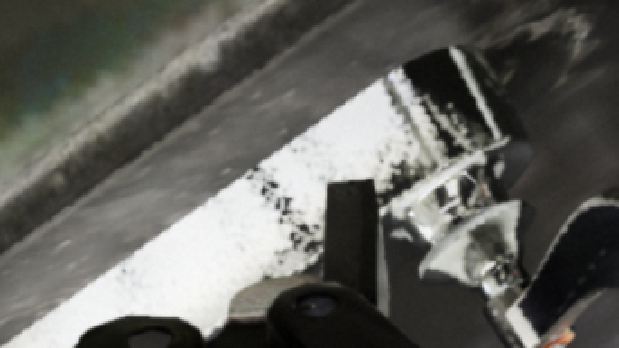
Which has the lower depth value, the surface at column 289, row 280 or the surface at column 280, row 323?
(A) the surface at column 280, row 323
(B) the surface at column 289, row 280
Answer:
A
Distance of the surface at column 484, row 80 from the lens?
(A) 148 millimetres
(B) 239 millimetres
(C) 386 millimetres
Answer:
B
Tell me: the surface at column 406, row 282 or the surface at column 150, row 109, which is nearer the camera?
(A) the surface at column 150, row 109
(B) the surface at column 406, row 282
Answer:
A
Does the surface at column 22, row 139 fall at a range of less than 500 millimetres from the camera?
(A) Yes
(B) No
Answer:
A
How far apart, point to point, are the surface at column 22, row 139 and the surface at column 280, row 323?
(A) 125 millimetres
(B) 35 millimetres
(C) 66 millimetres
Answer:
A
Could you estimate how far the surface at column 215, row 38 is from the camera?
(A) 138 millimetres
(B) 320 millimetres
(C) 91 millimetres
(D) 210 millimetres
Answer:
D
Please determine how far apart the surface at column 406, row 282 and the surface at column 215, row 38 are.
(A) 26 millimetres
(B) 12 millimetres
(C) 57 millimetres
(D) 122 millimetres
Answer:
D
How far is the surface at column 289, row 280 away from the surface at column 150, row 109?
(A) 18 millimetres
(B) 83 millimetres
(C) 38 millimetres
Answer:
B
